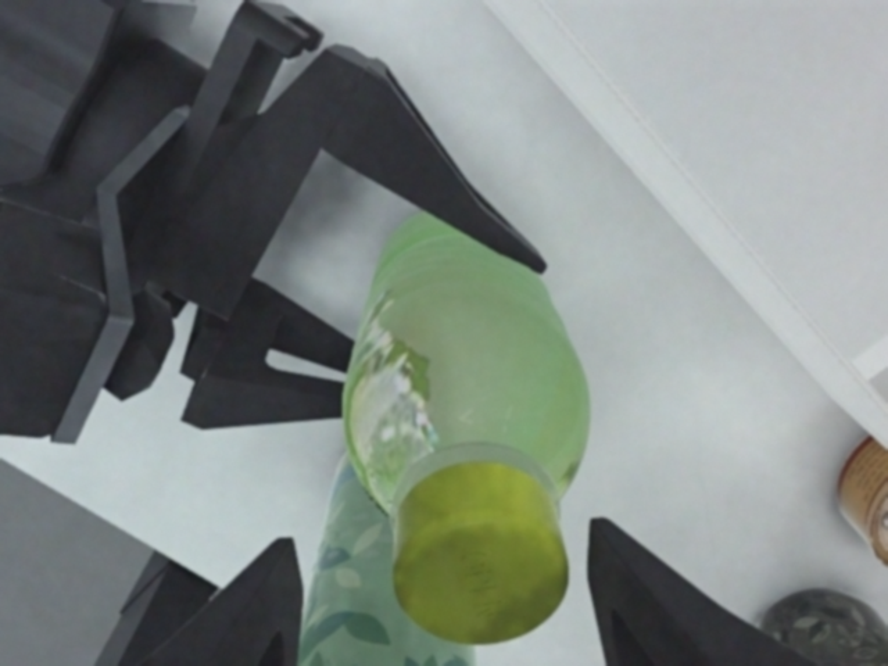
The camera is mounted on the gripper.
Is it a move to the right to line the TCP up with the spot at pixel column 487, row 103? (Y/N)
Answer:
Y
How far do the arm's fingertips sit from the spot at pixel column 164, row 242 (inches)? A rough figure will do.
Answer:
4 inches
The spot at pixel column 487, row 103 — how far ahead of the fingertips along the approach axis (inches)? A rough figure will do.
Answer:
6 inches
